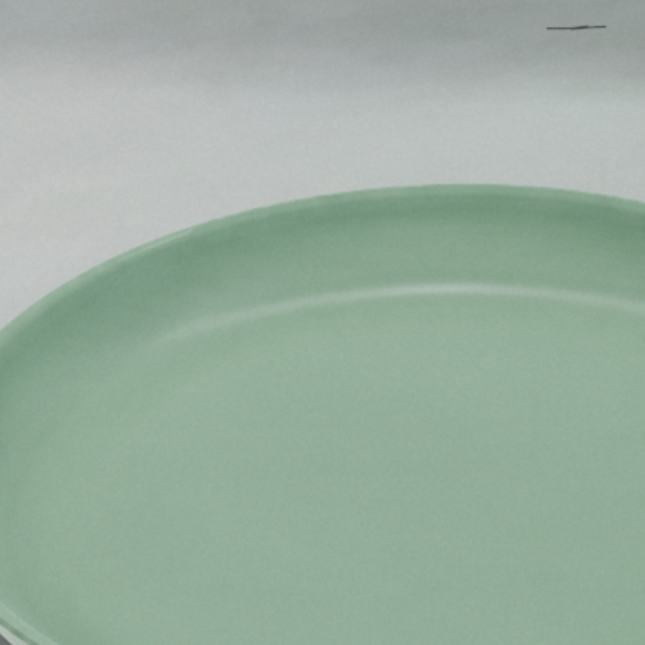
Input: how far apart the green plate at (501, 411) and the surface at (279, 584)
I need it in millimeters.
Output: ~74mm
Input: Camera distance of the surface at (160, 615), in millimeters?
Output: ~397mm
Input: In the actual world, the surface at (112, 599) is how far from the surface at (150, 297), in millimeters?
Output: ~102mm
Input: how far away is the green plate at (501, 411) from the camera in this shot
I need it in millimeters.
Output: ~448mm
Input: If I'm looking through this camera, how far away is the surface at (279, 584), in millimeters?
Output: ~402mm
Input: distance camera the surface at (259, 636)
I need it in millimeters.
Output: ~388mm
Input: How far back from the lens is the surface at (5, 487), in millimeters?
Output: ~432mm
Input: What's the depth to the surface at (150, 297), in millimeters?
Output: ~485mm
